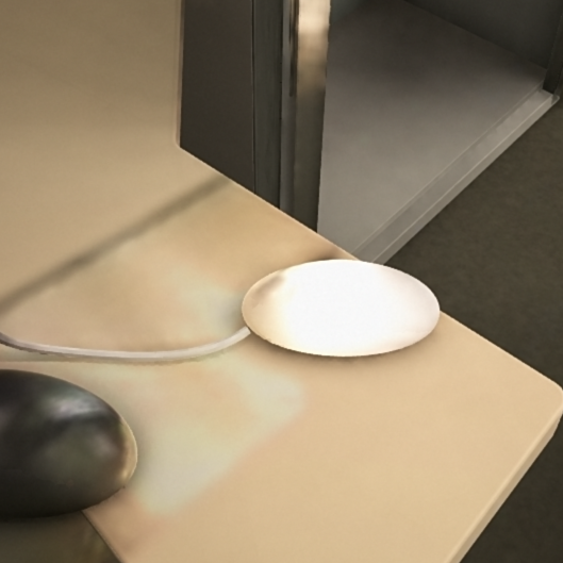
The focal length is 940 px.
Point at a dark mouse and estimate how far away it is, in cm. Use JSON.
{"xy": [81, 463], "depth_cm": 35.5}
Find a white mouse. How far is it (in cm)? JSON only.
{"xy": [285, 314], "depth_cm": 41.6}
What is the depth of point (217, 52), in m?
0.999
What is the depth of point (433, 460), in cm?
39.0
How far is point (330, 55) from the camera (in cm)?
187.2
